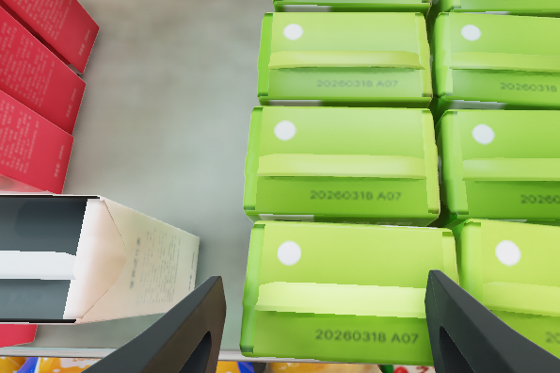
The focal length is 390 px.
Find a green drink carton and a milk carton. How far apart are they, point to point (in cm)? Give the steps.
Green drink carton: pixel (298, 307), depth ≈ 11.2 cm
Milk carton: pixel (69, 249), depth ≈ 12.1 cm
Offset in the image plane ≈ 7.4 cm
Depth offset = 12.1 - 11.2 = 0.9 cm
Distance = √(offset in the image plane² + depth offset²) = √(7.4² + 0.9²) = 7.5 cm
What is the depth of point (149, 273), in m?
0.160
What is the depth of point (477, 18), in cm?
15.1
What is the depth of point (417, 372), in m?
0.342
